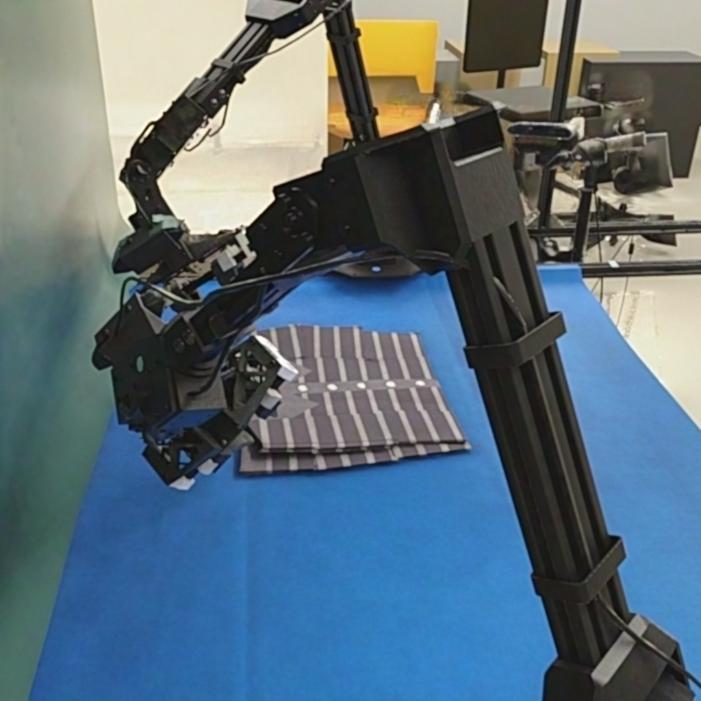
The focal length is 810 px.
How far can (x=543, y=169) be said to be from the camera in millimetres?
1367

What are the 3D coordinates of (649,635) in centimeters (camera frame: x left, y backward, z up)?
(-14.8, -39.9, -14.1)

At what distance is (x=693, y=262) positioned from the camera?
1.296 m

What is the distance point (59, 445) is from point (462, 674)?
44.8 centimetres

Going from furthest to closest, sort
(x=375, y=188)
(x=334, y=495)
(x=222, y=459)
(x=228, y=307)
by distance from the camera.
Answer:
1. (x=334, y=495)
2. (x=222, y=459)
3. (x=228, y=307)
4. (x=375, y=188)

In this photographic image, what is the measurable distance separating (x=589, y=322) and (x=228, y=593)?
679mm

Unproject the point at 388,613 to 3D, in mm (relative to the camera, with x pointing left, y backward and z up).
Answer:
(-32, -676, -220)

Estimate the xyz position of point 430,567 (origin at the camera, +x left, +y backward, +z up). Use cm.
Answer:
(-7.2, -72.3, -19.4)

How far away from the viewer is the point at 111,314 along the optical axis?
3.554 feet

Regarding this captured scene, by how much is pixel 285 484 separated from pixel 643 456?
1.271 feet

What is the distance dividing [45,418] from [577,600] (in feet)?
1.974

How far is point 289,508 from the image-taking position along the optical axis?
78.9cm

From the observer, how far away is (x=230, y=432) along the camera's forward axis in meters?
0.710

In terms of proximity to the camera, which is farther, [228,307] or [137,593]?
[137,593]

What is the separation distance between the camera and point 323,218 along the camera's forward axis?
1.150 ft

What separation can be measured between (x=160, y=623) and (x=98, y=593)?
6.7 cm

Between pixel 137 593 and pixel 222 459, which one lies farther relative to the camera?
pixel 222 459

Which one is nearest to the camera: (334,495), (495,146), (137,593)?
(495,146)

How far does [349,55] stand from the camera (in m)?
1.064

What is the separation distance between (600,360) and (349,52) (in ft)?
1.706

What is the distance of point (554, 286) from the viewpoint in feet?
4.049

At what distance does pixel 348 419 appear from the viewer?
2.956 feet

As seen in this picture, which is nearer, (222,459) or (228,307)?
(228,307)
